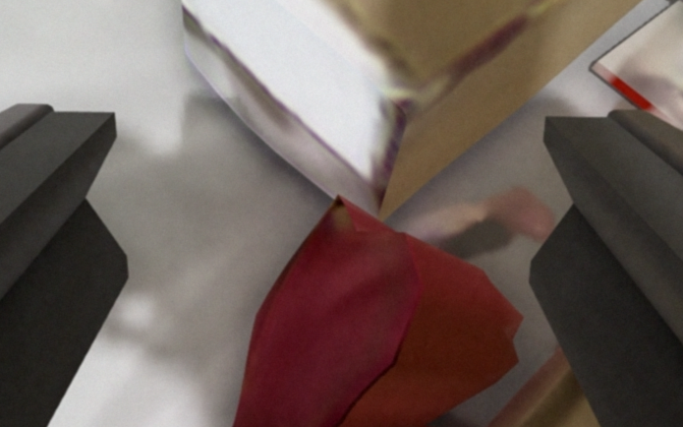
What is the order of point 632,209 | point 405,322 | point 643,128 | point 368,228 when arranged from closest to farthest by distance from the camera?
1. point 632,209
2. point 643,128
3. point 405,322
4. point 368,228

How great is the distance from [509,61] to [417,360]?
0.189 ft

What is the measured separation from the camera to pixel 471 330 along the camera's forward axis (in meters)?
0.132

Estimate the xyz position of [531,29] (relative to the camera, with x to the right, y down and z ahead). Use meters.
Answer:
(0.032, -0.031, 0.143)

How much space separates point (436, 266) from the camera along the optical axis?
12.9 centimetres

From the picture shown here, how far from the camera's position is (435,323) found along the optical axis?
123 mm

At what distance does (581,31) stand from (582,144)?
0.295 ft

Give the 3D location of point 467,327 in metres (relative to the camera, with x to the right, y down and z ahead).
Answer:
(0.019, 0.018, 0.131)

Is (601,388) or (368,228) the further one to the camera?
(368,228)

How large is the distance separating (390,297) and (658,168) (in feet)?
0.155

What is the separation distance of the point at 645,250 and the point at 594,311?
0.020 metres

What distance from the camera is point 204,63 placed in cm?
16.5

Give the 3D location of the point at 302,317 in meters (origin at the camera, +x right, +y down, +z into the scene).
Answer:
(-0.006, 0.015, 0.125)

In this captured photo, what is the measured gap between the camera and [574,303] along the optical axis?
91 millimetres

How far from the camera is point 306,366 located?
0.121 meters

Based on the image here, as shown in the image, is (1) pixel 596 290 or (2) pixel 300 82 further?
(2) pixel 300 82

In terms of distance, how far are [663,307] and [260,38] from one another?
9.2cm

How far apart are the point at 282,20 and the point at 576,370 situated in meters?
0.076

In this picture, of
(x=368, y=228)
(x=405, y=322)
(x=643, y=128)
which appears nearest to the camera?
(x=643, y=128)

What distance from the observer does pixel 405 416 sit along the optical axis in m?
0.129

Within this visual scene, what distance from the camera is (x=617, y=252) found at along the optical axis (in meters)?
0.084

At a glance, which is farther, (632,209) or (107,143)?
(107,143)

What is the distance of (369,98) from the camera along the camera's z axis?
5.23 inches
